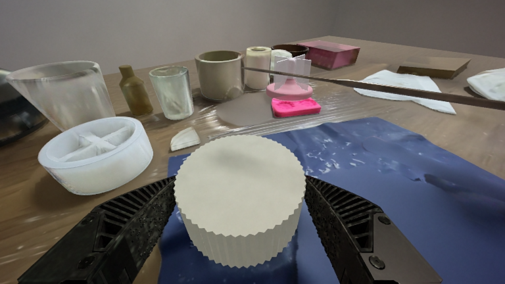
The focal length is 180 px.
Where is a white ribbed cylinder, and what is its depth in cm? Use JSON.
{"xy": [244, 200], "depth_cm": 10.5}
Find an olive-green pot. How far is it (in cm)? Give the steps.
Pixel: (215, 81)
Edges: (198, 74), (244, 74)
Span in the image = 244 − 198 = 46 px
Physical span ≈ 9.0 cm
Depth = focal length × physical span ÷ span in the image = 180 × 9.0 ÷ 46 = 35.2 cm
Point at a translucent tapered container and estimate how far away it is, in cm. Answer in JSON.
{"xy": [76, 95], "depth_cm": 21.5}
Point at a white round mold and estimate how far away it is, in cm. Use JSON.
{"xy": [93, 156], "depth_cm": 19.3}
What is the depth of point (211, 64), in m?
0.319
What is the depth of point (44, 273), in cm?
6.4
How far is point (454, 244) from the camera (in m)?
0.145
